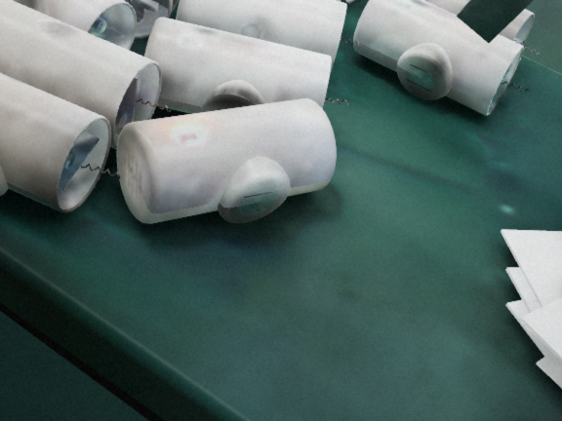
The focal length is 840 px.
- I'd like the distance from the camera to point (224, 159). Measure in cm. Round it. Don't use digits.
- Thirty-six centimetres.
- Give me the range from the camera to point (291, 102). Measure in cm. Round it. Don't use digits.
- Forty centimetres.
- What's the distance from my viewpoint to the tube @ (283, 142) (cm)? Round it. Don't use digits.
- Thirty-eight centimetres.
- Is point (78, 3) less than 100 centimetres away from where the picture was taken? Yes or no?
- Yes.
- Tell me the distance between the camera and point (466, 6). Measure in cm. Round it. Don't use digits.
- Forty-two centimetres.
- how far apart the tube @ (283, 142) and point (213, 82)
Measure in cm. Round it. Don't use digits.
- Six centimetres.
